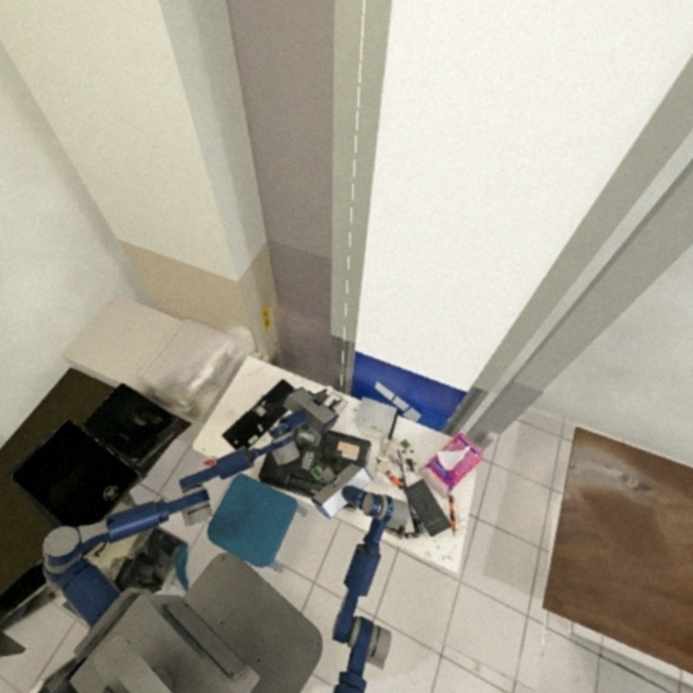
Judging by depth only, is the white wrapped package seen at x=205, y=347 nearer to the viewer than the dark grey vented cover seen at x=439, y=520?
No.

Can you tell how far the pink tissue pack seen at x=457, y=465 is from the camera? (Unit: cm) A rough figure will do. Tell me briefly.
128cm, roughly.

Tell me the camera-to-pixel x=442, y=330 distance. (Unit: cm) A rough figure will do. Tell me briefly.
I'd say 105cm.

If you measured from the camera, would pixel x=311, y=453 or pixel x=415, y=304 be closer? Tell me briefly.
Pixel x=415, y=304.

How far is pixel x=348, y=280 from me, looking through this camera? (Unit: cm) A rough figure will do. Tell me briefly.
Maybe 102cm.

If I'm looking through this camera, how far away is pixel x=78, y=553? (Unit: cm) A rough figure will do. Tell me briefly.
Approximately 92cm.

